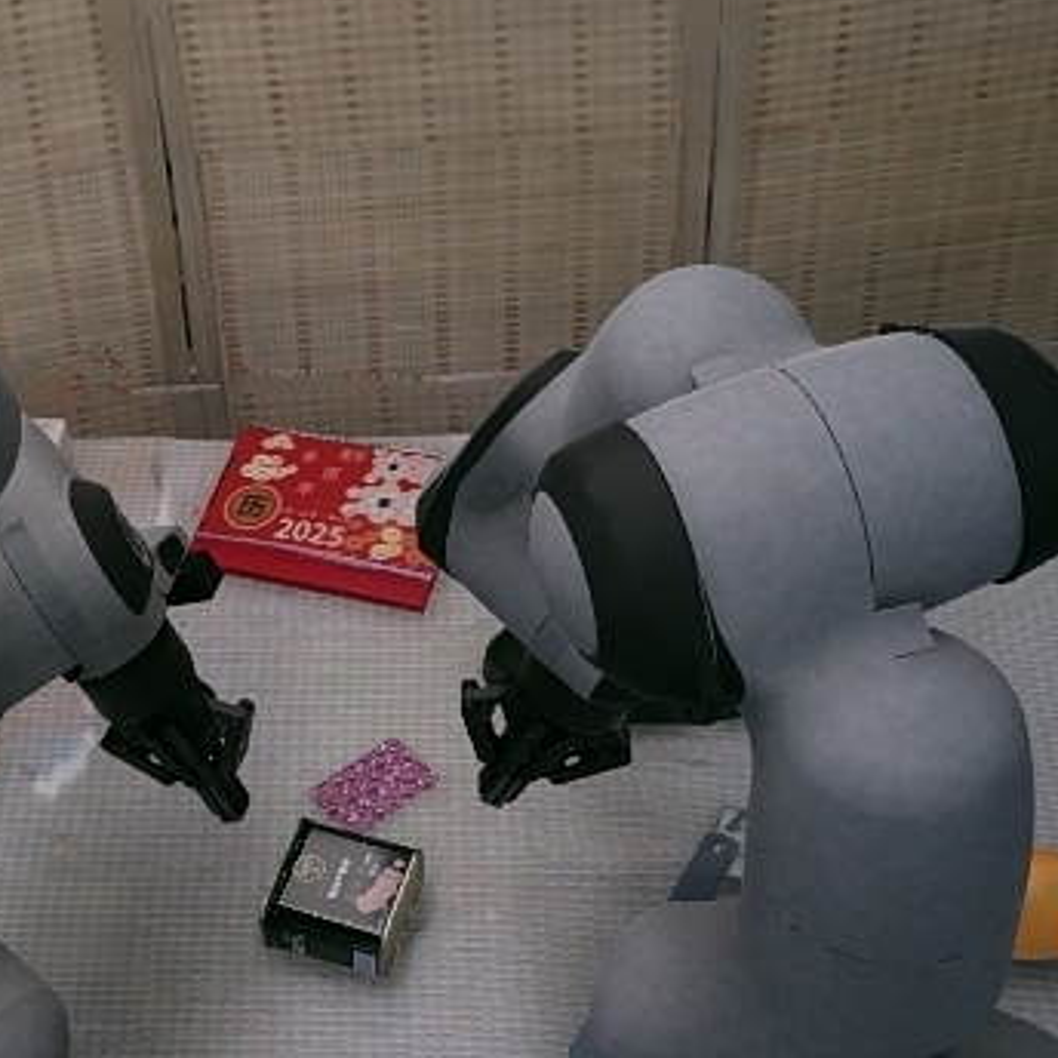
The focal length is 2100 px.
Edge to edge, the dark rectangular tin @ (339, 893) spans 0.3 ft.
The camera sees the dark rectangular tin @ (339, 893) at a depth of 4.8 ft.
